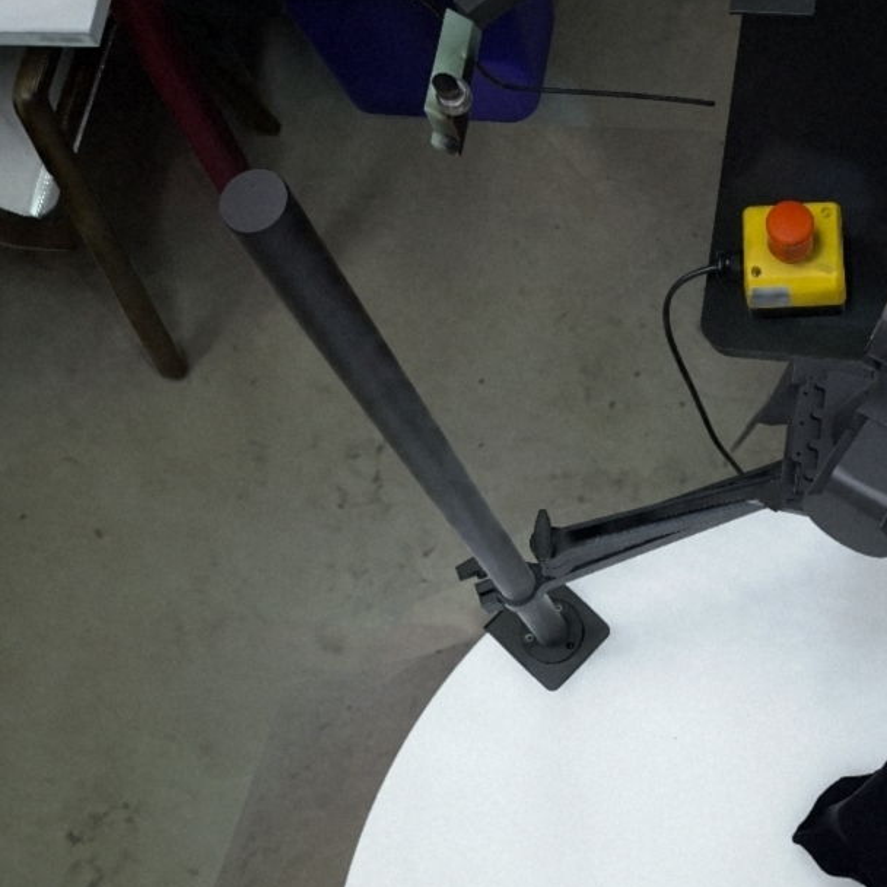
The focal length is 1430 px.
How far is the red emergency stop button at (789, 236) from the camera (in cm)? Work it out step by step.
True size ≈ 4.9 cm
Edge pixels: (789, 201), (789, 262)
Size in pixels = 262 - 201 = 61 px
Depth = focal length · true size / size in pixels = 1430 · 4.9 / 61 = 114.9 cm
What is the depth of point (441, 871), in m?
1.184
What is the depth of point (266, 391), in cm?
213.5
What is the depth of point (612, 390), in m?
2.058
